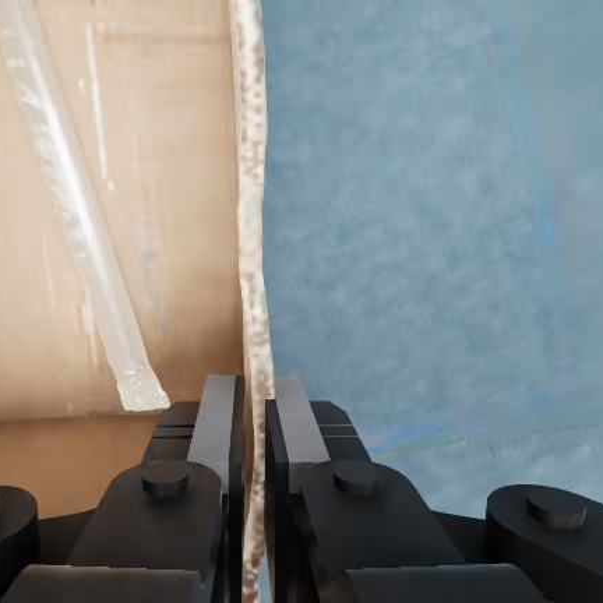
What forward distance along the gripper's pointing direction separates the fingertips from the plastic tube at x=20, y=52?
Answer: About 5.3 inches
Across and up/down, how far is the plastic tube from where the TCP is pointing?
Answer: Left by 3.3 inches, up by 3.6 inches
